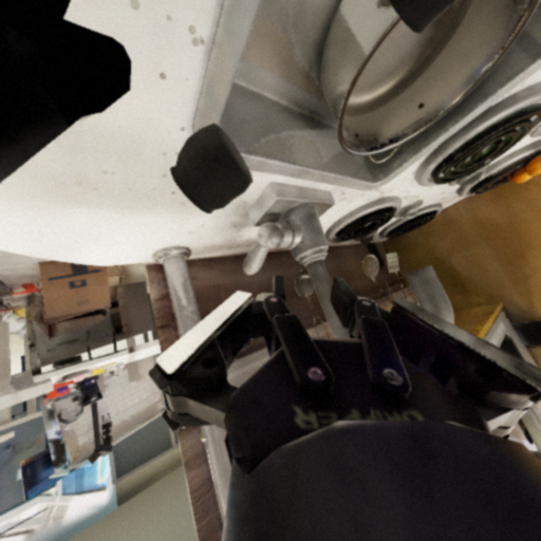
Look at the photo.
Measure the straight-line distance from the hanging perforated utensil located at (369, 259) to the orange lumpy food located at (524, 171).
26 cm
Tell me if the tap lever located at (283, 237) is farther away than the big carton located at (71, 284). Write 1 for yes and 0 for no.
0
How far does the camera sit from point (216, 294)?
30 cm
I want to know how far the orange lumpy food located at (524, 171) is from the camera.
34 cm
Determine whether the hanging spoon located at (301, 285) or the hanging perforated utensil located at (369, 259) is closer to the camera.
the hanging spoon
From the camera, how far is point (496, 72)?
18 cm
